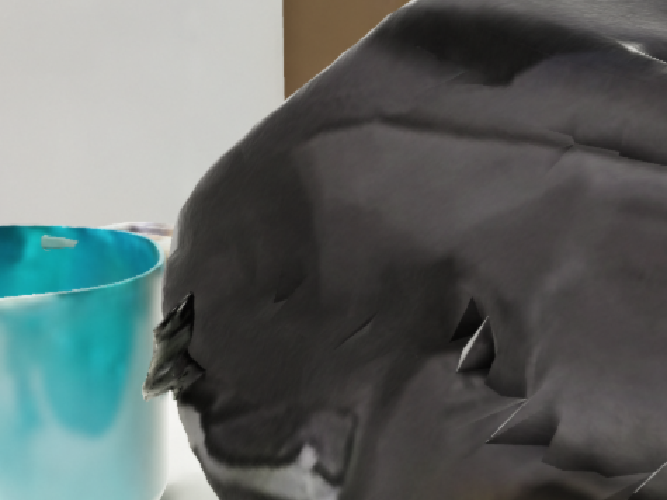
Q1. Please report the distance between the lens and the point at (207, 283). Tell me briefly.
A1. 571 millimetres from the camera.

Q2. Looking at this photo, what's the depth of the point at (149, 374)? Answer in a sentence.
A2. Its depth is about 519 millimetres.

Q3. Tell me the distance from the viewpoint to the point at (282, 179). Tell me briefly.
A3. Approximately 550 millimetres.

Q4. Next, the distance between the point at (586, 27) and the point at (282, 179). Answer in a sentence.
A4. It comes to 104 millimetres.

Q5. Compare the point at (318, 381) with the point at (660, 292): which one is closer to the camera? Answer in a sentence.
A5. The point at (660, 292) is closest.

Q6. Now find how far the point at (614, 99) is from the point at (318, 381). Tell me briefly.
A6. Estimated: 105 millimetres.

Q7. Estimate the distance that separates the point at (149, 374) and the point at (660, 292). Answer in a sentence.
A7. The distance is about 157 millimetres.

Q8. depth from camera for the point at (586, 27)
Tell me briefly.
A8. About 487 millimetres.

